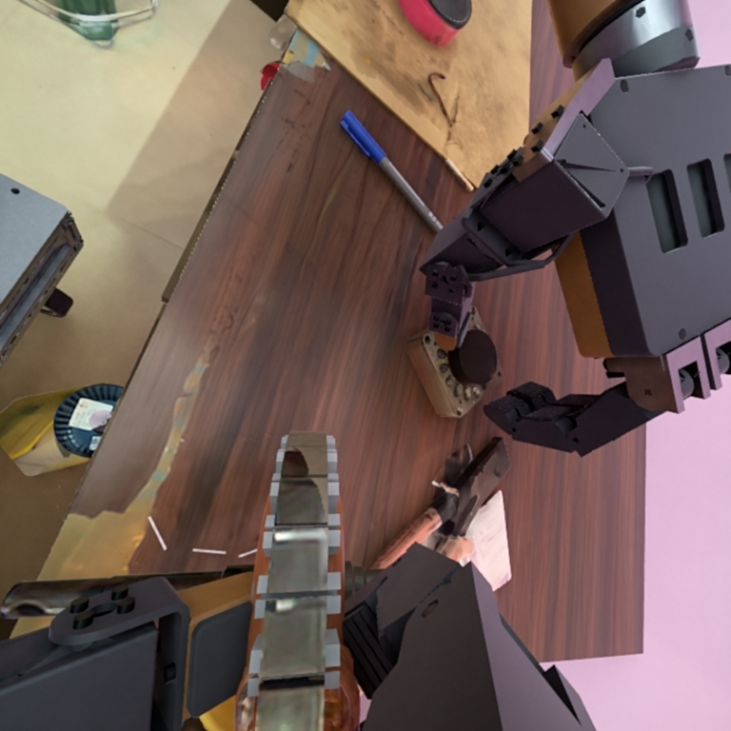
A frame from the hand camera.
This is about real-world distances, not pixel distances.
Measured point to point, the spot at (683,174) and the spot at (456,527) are 259 mm apart.
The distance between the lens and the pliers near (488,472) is 300 mm.
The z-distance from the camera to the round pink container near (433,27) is 323 mm.
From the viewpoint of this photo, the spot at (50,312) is 760 mm away.
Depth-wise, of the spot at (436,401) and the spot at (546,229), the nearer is the spot at (546,229).
